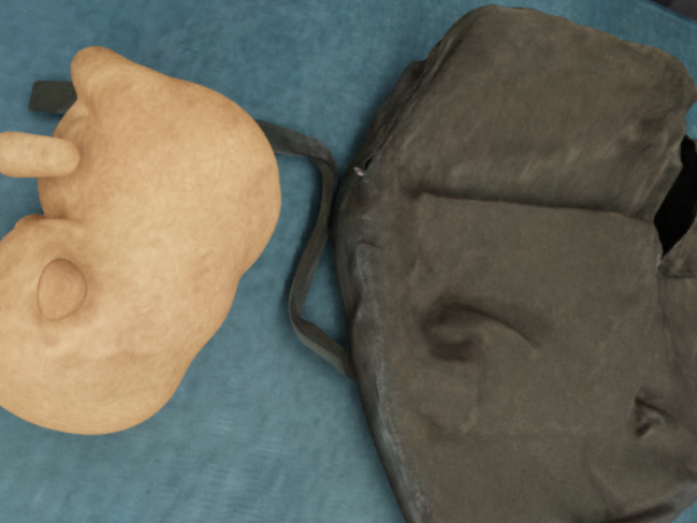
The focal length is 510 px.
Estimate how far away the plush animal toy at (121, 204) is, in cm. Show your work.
Actual size ≈ 18.5 cm
Opposite edges: (6, 410), (190, 81)
Size in pixels = √((190 - 6)² + (410 - 81)²) = 377 px
Depth = focal length × actual size / size in pixels = 510 × 18.5 / 377 = 25.0 cm
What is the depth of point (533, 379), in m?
0.385
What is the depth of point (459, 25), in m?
0.366
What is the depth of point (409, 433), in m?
0.353
